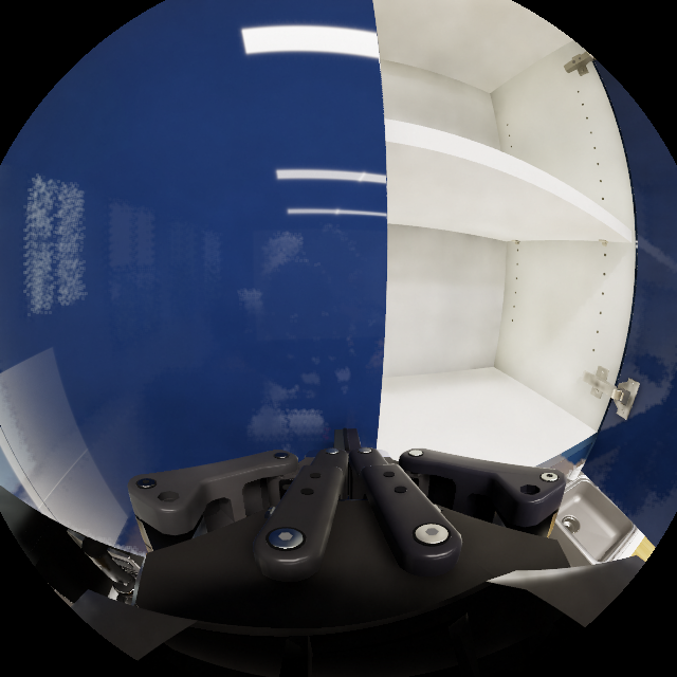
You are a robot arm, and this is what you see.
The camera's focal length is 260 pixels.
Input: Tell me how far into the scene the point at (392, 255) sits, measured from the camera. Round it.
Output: About 47 cm from the camera.
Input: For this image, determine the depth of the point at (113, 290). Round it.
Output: Close to 11 cm.
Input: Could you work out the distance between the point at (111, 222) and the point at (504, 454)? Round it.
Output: ~45 cm
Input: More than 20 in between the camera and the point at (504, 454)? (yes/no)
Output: No
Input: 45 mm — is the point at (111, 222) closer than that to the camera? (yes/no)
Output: No
